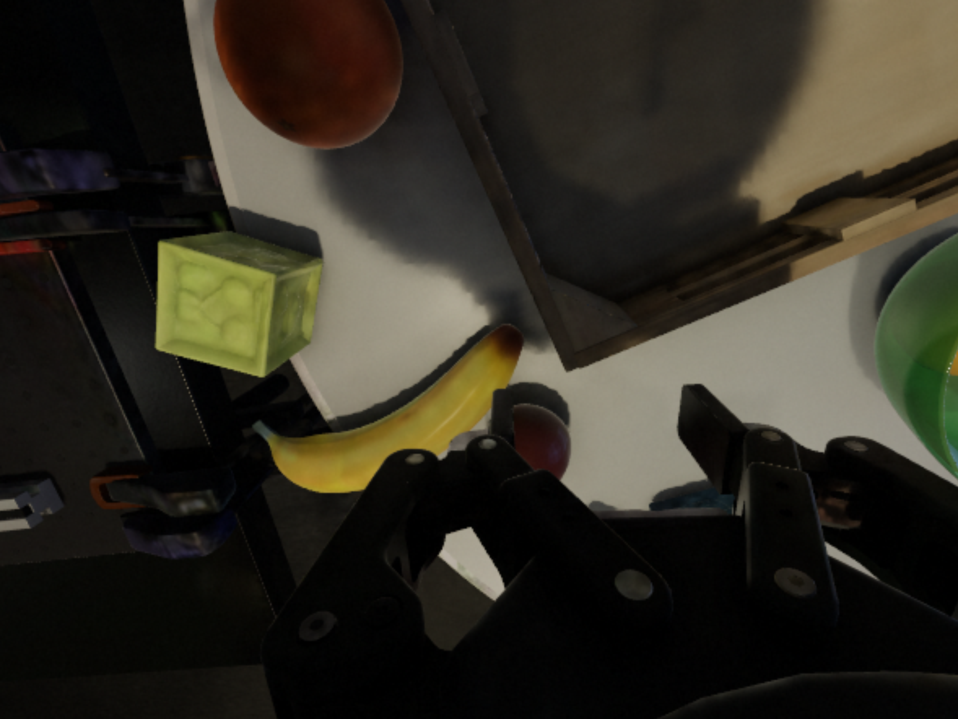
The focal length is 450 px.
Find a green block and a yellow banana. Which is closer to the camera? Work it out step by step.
Green block: at (261, 287), depth ≈ 21.1 cm
Yellow banana: at (308, 456), depth ≈ 26.6 cm
Depths: 21.1 < 26.6
Closer: green block
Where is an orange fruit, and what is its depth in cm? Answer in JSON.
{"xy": [319, 90], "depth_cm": 17.1}
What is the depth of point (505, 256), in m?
0.26
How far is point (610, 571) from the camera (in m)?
0.07
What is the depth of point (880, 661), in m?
0.07
